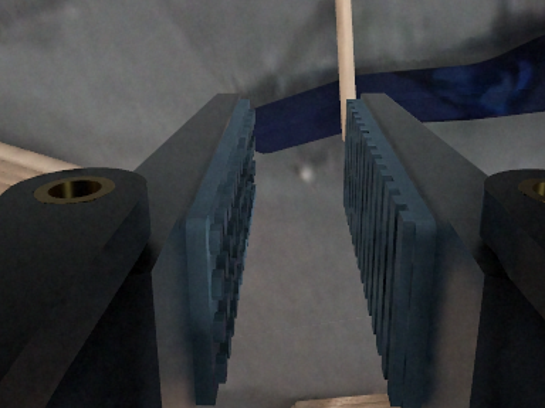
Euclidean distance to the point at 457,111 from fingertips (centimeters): 8.4
